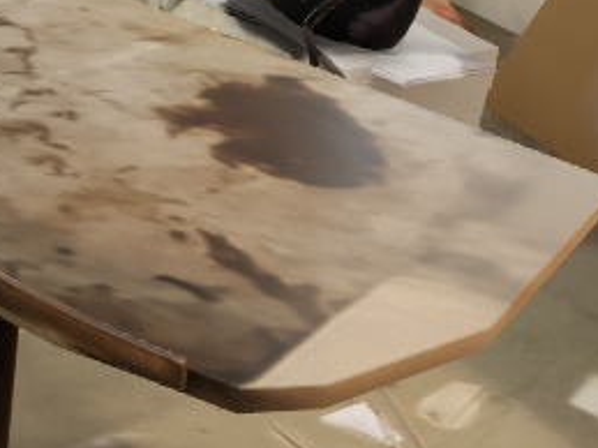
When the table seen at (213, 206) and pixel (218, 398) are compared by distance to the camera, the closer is pixel (218, 398).
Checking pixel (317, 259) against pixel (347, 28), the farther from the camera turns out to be pixel (347, 28).
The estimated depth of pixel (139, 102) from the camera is 46.4 inches.
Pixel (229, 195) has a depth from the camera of 41.2 inches.
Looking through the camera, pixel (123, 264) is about 36.3 inches away.
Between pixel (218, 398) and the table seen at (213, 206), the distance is 9.3 inches.
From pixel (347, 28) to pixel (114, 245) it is 61.7 inches.
